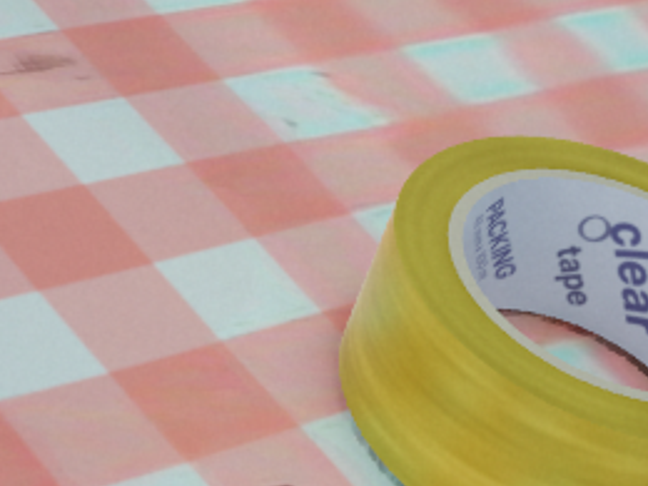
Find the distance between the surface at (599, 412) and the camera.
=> 532 mm
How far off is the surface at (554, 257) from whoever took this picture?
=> 617 mm
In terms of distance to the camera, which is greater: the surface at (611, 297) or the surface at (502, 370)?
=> The surface at (611, 297)
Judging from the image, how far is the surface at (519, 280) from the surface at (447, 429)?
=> 83 mm
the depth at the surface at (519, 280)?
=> 620 mm
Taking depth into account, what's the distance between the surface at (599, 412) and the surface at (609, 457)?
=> 10 mm
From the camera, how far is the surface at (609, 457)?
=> 533 mm
